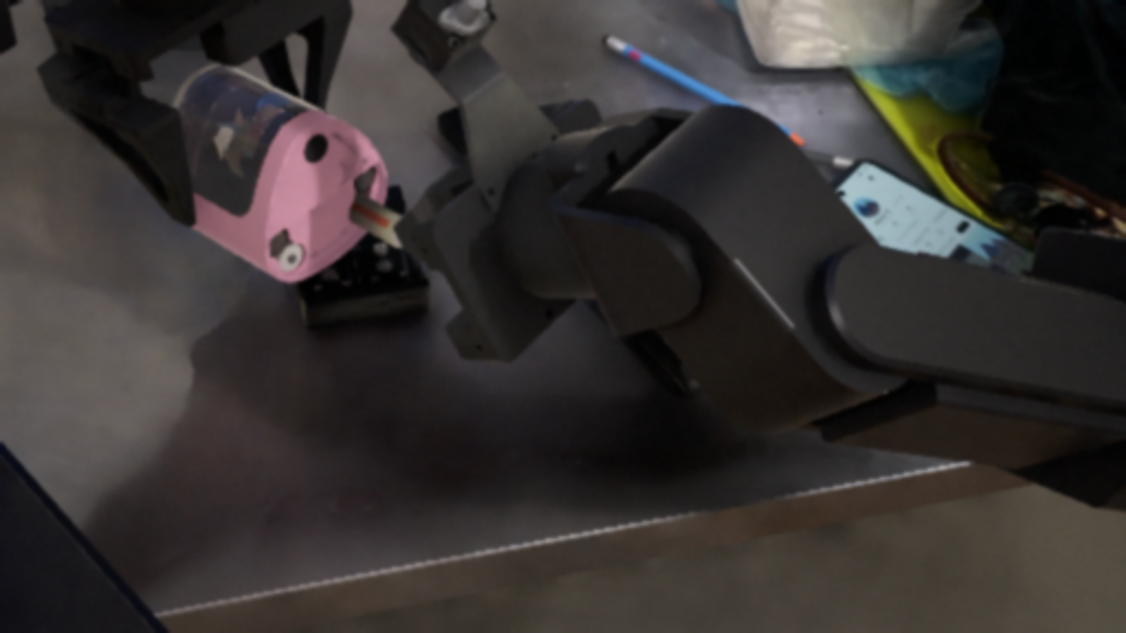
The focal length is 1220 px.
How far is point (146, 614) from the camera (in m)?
0.172
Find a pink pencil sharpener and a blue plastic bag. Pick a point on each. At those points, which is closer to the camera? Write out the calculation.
Pink pencil sharpener: pixel (324, 152), depth ~ 53.3 cm
Blue plastic bag: pixel (975, 56), depth ~ 83.6 cm
Comparison: 53.3 < 83.6
Closer to the camera: pink pencil sharpener
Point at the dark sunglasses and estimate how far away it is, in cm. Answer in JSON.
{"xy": [1056, 214], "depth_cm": 73.4}
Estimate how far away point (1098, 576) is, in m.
1.432
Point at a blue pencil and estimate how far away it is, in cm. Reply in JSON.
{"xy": [636, 56], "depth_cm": 81.3}
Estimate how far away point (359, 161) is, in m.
0.556
